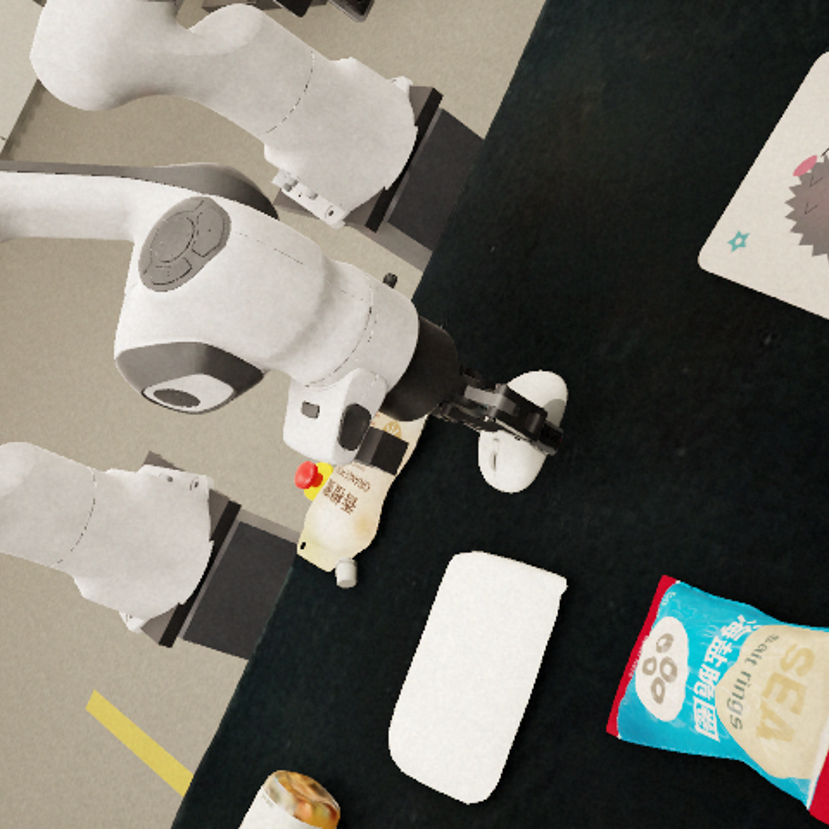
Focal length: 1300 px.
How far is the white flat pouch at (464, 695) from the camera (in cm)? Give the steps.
True size ≈ 19.3 cm
Edges: (431, 787), (514, 561)
Size in the image = √((514 − 431)² + (787 − 561)²) = 241 px
Depth = focal length × true size ÷ size in the image = 1300 × 19.3 ÷ 241 = 104.1 cm
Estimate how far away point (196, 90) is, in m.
1.287
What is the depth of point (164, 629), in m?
1.380
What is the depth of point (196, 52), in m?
1.250
